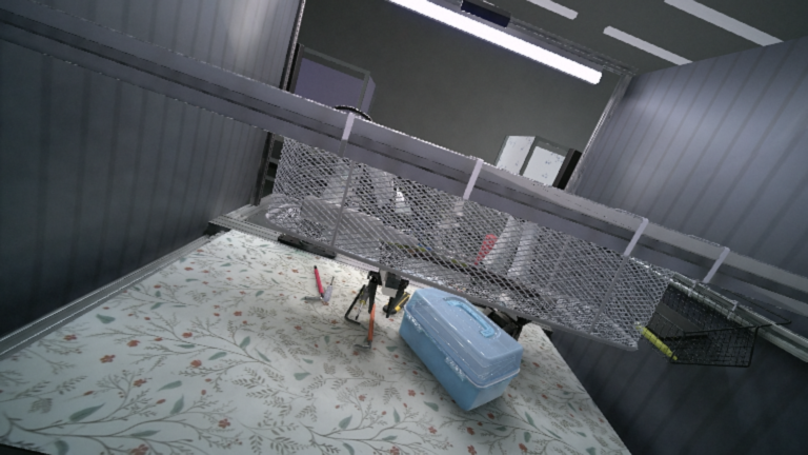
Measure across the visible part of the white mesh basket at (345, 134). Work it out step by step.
Actual size ~ 36.8 cm
Edge pixels: (280, 160), (659, 295)
Size in the image = sqrt((659 - 280)**2 + (295 - 160)**2) = 402 px
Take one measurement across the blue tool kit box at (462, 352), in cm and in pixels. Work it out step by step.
Actual size ~ 28.4 cm
Edge pixels: (405, 304), (505, 388)
Size in the image = sqrt((505 - 405)**2 + (388 - 304)**2) = 131 px
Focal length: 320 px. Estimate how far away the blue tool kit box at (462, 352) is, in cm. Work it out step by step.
Distance = focal length * actual size / size in the image = 320 * 28.4 / 131 = 69.4 cm
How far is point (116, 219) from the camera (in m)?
0.639
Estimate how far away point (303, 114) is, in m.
0.223
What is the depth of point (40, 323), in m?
0.553
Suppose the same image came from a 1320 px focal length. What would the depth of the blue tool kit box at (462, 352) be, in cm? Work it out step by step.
Distance = focal length * actual size / size in the image = 1320 * 28.4 / 131 = 286.2 cm
